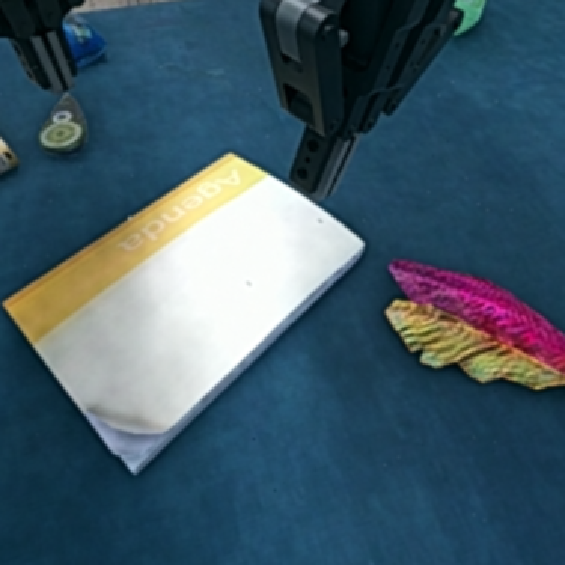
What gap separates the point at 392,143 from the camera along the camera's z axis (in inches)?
16.10

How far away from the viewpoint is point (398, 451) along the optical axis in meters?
0.271

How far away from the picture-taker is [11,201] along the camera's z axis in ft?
1.176

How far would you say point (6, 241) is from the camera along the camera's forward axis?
0.337 m

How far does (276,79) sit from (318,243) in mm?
166

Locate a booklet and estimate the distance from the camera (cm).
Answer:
[154,309], 29.5 cm

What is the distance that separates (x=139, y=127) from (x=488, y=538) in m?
0.394

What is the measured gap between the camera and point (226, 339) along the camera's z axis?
0.287 metres

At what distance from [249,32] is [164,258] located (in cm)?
33.7

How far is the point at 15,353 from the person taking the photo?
0.291 meters

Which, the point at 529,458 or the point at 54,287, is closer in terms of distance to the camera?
the point at 529,458

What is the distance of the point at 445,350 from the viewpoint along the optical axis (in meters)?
0.295

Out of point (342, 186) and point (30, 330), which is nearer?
point (30, 330)

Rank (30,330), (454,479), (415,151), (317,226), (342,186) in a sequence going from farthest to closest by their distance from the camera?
(415,151) > (342,186) > (317,226) > (30,330) > (454,479)

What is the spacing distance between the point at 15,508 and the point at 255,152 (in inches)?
11.80

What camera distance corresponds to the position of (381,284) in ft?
1.080

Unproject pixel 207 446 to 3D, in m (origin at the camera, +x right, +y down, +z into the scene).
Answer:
(-0.043, 0.090, 0.267)

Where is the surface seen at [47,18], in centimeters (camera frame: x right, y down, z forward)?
(-13.4, -15.1, 24.2)
